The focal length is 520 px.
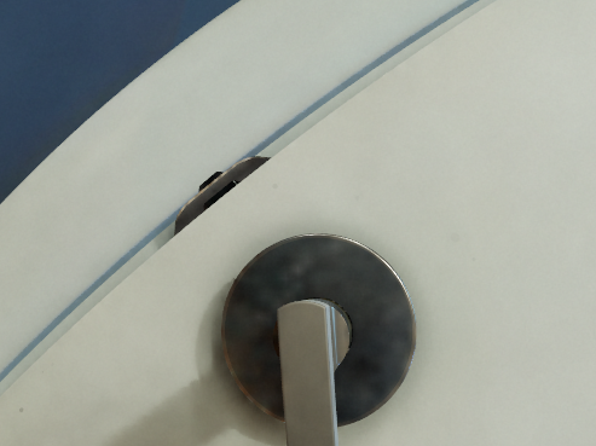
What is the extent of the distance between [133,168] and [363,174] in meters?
0.091

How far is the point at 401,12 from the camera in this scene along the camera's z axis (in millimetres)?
205

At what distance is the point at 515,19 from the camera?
0.624 ft

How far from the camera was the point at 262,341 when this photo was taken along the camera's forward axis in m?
0.171

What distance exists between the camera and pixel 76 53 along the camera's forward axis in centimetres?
22.8

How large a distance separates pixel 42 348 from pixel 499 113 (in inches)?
8.57

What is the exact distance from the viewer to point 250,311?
0.568 ft

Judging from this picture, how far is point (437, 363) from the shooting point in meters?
0.176

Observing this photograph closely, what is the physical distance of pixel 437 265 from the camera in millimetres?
181

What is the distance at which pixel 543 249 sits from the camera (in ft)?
0.583

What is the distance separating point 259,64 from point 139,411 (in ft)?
0.468

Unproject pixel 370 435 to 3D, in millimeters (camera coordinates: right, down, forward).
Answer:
(25, 76, 175)

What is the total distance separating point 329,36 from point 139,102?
0.265ft

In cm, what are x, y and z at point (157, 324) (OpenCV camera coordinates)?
(-5.3, 3.7, 18.7)

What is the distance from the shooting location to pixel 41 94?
0.744ft

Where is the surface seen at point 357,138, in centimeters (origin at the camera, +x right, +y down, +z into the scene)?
(2.1, -3.1, 18.9)

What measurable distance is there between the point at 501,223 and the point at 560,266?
0.093 ft
